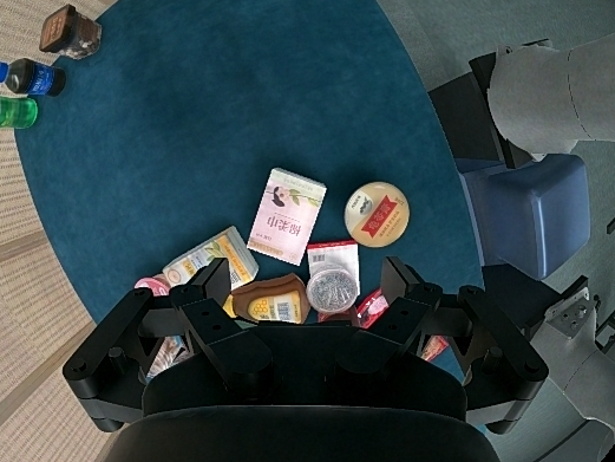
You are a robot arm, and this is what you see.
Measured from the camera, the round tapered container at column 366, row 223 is 30.2 cm away.
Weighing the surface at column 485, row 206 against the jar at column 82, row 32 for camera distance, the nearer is the jar at column 82, row 32.
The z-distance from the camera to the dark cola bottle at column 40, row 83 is 22.8 cm.
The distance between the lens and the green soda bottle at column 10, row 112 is 22.5 cm.
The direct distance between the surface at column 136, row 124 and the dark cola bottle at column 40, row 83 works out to 20.9 cm.
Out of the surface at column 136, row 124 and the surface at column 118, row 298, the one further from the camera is the surface at column 118, row 298.
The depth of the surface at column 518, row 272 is 56.1 cm.
